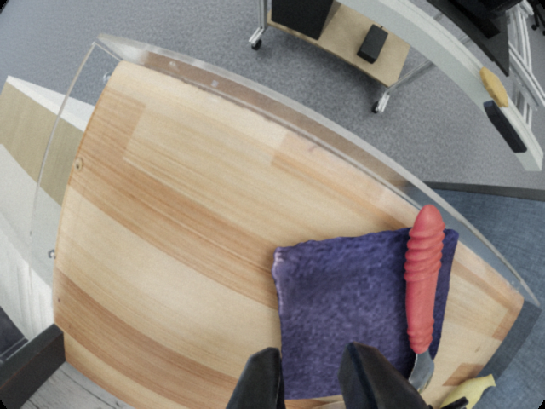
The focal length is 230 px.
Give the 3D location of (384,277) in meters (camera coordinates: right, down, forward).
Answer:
(0.054, 0.035, 0.099)

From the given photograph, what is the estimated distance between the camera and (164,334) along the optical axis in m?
0.11

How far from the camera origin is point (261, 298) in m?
0.11

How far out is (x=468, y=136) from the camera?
0.69 m

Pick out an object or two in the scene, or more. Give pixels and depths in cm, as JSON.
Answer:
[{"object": "fork", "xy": [420, 267], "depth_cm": 8.4}]

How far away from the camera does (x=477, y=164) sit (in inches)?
27.64

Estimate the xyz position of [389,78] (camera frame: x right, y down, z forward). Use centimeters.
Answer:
(36.4, -39.0, 58.0)

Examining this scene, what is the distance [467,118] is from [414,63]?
1.075 ft

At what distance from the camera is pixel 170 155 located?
0.10m

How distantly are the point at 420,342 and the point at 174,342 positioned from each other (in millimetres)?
139

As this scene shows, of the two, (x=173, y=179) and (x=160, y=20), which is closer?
(x=173, y=179)

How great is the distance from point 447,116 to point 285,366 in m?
0.99

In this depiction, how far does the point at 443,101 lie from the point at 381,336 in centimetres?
96.4

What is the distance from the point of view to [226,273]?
0.345 feet

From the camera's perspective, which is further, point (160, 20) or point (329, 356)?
point (160, 20)

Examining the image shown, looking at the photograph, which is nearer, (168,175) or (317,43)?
(168,175)

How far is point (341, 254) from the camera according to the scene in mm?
96

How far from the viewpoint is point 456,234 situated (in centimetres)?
9.6
